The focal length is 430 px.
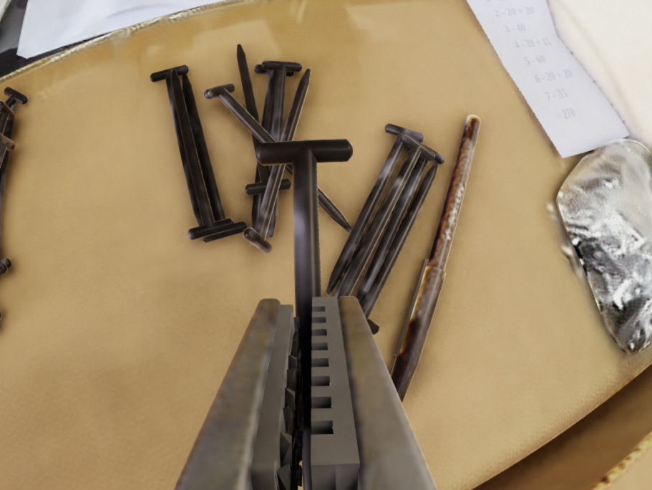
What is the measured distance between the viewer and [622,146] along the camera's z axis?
0.717 ft

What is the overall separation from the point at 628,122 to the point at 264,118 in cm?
23.4

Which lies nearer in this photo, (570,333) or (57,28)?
(570,333)

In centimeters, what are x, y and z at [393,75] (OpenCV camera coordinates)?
(3.6, -9.1, 21.6)

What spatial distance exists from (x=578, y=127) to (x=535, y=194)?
66 mm

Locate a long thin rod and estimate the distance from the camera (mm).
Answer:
[415, 339], 170 mm

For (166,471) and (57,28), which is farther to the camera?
(57,28)

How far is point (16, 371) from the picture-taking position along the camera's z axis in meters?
0.15

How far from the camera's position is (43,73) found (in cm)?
18.6

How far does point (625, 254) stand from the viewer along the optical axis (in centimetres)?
18.7

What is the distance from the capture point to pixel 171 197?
180 mm

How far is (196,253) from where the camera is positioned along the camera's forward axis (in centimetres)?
17.5

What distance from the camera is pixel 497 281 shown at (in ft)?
0.64

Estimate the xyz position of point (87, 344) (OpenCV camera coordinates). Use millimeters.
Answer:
(-100, 40, 157)

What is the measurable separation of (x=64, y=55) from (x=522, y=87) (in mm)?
265

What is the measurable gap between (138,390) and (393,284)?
11.8cm

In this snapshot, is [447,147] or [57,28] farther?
[57,28]

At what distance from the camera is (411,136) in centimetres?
19.7

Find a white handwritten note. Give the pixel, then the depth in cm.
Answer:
[524,54], 24.0 cm
